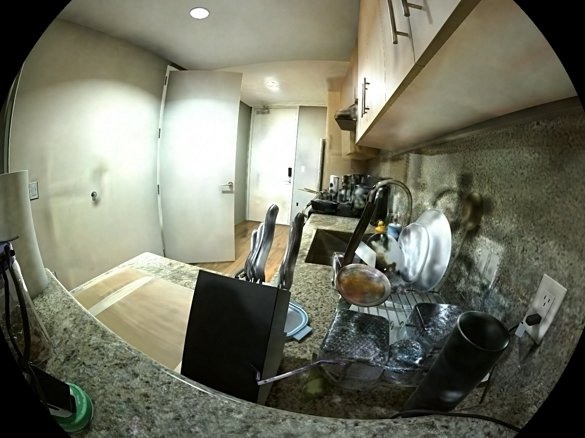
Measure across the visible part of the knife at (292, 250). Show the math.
Actual size: about 12.6 cm
Opposite edges: (284, 289), (300, 212)
Apparent size = sqrt((300 - 284)^2 + (289 - 212)^2) = 79 px
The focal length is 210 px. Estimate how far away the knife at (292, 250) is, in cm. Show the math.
Distance = focal length * actual size / apparent size = 210 * 12.6 / 79 = 33.5 cm
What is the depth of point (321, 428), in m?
0.155
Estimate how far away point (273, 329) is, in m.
0.268
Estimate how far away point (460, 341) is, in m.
0.165
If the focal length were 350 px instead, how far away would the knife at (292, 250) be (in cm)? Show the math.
Distance = focal length * actual size / apparent size = 350 * 12.6 / 79 = 55.8 cm
